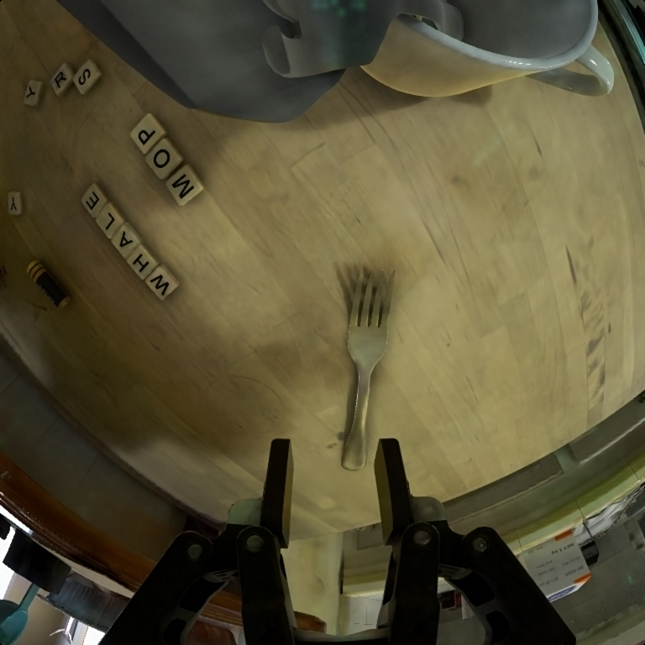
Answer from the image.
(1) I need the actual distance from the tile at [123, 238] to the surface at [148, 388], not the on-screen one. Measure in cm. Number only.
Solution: 13.9
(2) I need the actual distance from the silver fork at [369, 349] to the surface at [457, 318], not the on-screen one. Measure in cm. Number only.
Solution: 6.5
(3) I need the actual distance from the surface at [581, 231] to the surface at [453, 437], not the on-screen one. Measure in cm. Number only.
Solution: 20.8
